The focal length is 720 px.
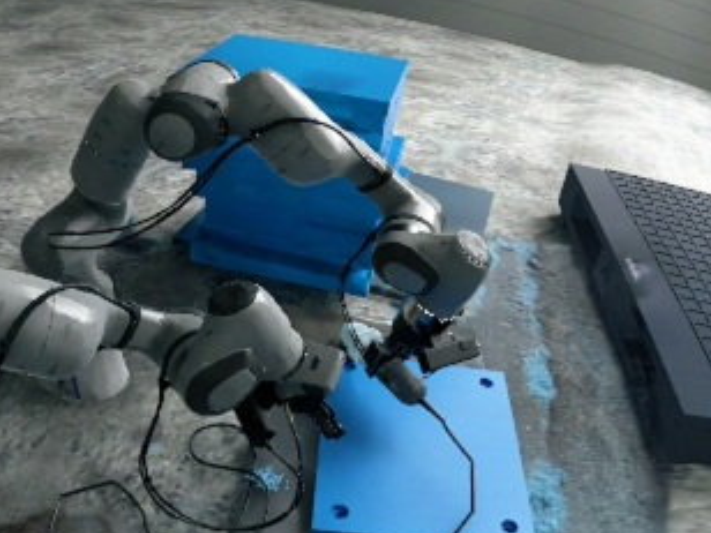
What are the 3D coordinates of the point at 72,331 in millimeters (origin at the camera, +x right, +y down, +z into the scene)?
(-309, 64, 747)

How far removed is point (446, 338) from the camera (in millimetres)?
1195

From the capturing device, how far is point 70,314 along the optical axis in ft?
2.457

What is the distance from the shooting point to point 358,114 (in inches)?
52.94

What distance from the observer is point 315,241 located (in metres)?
1.641

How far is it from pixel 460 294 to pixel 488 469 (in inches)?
13.30

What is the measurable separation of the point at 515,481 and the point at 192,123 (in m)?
0.796

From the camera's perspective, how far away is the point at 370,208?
1.534 metres

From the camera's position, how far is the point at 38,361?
0.729 metres

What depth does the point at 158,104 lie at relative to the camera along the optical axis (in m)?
0.942

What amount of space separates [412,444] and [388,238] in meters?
0.391

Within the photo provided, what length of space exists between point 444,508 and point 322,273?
654 millimetres

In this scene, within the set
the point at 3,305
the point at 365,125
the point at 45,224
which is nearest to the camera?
the point at 3,305

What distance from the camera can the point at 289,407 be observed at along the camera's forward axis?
3.365ft

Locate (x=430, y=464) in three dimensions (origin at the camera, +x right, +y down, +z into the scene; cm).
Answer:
(12.9, 34.2, 121.0)

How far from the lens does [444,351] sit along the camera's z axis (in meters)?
1.167

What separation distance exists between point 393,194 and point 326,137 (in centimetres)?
19.3

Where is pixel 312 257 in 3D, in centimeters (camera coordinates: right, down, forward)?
(-9.7, -2.1, 164.2)

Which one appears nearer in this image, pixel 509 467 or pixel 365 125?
pixel 509 467

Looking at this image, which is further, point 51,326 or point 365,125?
point 365,125

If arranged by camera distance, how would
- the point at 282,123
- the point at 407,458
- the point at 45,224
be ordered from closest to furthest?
the point at 282,123 → the point at 45,224 → the point at 407,458

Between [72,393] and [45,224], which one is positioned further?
[72,393]

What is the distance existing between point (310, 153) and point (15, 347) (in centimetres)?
48.4
